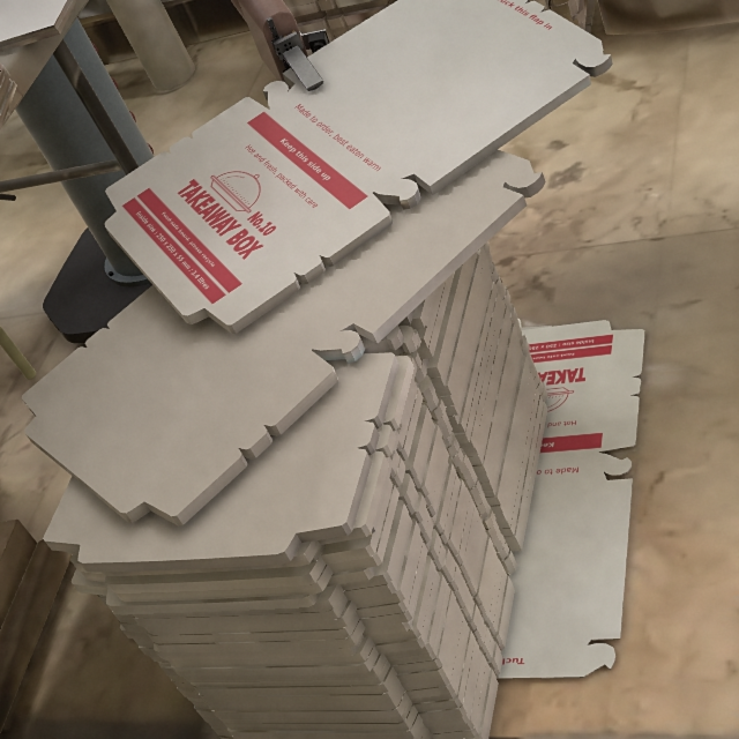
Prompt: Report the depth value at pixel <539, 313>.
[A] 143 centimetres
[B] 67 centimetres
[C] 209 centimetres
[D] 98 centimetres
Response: C

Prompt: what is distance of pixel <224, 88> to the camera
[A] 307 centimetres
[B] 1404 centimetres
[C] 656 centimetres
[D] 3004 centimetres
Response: A

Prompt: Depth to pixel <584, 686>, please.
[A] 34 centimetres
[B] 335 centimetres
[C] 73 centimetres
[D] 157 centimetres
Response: D

